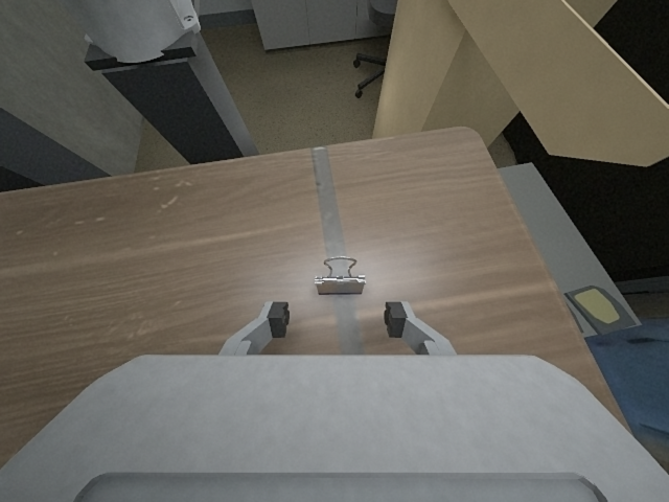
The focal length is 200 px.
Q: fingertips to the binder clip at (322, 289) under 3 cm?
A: No
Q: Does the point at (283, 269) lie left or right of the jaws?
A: Left, judging by the image.
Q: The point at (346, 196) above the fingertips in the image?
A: Yes.
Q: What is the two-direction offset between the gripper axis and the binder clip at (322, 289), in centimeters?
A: To line the gripper up with the binder clip at (322, 289) in its own frame, it should move 1.3 cm to the left and 1.8 cm down.
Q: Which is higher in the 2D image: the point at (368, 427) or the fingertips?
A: In the 2D image, the fingertips appear higher than the point at (368, 427).
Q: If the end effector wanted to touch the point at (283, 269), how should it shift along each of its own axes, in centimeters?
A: In the tool frame, the offset from the fingertips to the point at (283, 269) is 5.7 cm to the left, 1.5 cm down and 7.4 cm forward.
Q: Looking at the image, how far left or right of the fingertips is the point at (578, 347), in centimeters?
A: 22.7 cm to the right to line up with the point at (578, 347).
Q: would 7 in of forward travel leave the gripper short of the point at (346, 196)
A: No
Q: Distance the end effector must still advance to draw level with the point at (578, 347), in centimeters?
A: 1.5 cm from the fingertips.
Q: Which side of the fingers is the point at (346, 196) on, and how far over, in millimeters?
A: Probably 13 mm to the right.
